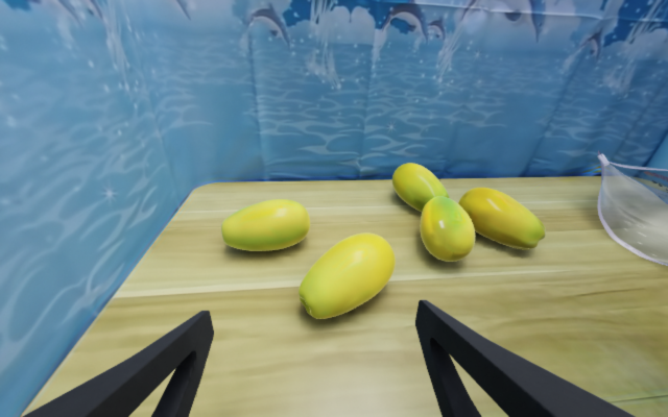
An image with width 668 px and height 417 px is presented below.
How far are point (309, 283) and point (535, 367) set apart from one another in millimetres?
196

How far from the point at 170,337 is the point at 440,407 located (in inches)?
3.81

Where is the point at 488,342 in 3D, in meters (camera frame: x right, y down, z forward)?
(0.046, 0.039, 0.074)

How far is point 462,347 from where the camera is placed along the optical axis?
77mm

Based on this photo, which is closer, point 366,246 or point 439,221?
point 366,246

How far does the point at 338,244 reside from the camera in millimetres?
267

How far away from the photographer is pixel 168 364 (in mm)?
78

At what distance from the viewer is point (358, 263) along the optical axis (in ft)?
0.80

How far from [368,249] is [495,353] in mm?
185

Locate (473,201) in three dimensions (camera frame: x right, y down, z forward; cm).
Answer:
(20.1, -1.0, 36.3)

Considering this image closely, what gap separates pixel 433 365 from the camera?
0.312 feet

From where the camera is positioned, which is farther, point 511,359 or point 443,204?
point 443,204

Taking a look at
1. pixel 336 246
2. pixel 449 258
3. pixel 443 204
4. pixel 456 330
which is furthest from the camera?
pixel 443 204

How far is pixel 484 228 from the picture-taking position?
0.36 m

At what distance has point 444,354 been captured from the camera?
0.10 metres

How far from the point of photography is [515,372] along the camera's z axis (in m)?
0.06

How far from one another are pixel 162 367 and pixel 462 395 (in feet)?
0.32
